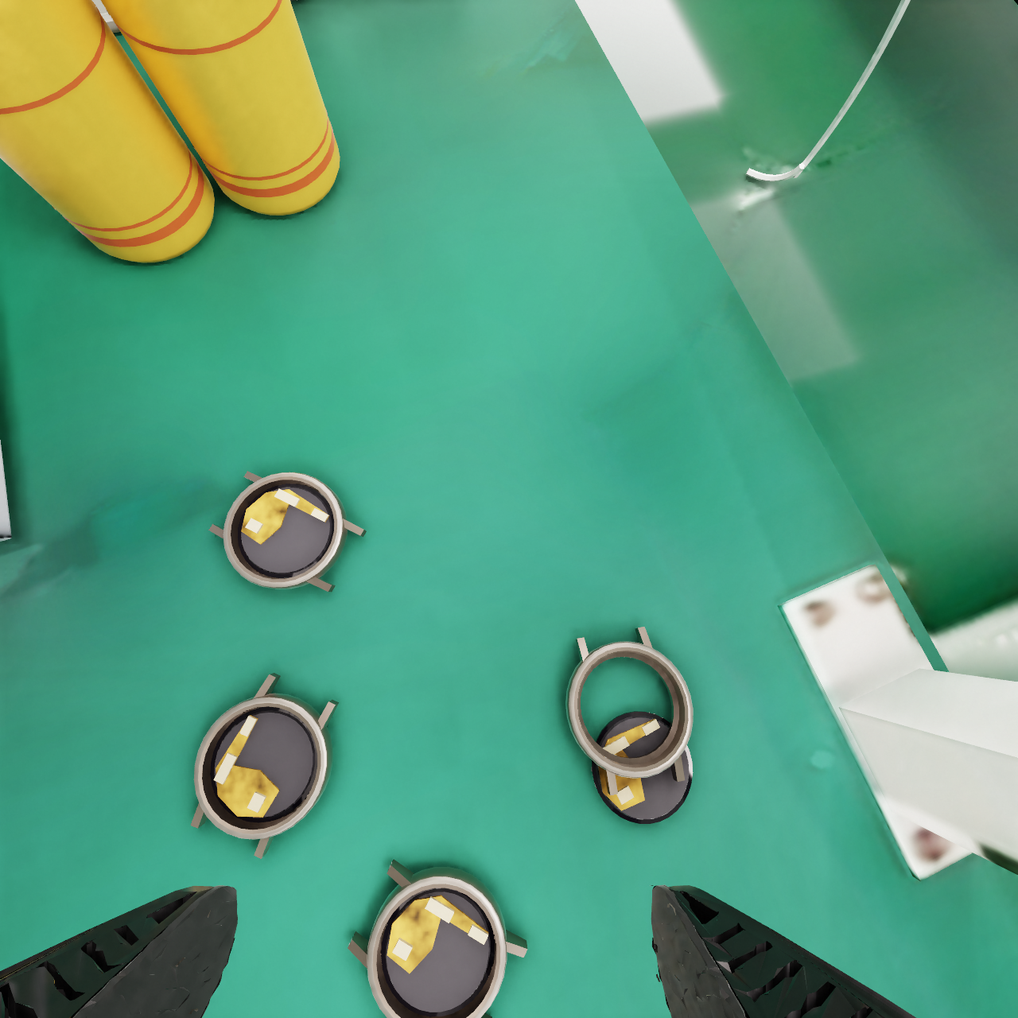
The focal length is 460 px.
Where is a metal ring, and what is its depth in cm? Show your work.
Position in the image: (671, 743)
Edge pixels: (568, 722), (690, 697)
Size in pixels = √((690 − 568)² + (722 − 697)²) = 125 px
Real size ≈ 4.4 cm
Distance = focal length × real size ÷ size in pixels = 460 × 4.4 ÷ 125 = 16.2 cm
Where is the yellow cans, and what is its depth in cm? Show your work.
Position in the image: (246, 80)
Edge pixels: (178, 121), (303, 41)
Size in pixels = √((303 − 178)² + (121 − 41)²) = 148 px
Real size ≈ 5.5 cm
Distance = focal length × real size ÷ size in pixels = 460 × 5.5 ÷ 148 = 17.1 cm
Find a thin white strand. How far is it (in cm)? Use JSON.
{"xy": [796, 172], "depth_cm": 21.4}
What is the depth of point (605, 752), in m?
0.161
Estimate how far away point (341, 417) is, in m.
0.191
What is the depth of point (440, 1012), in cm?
14.5
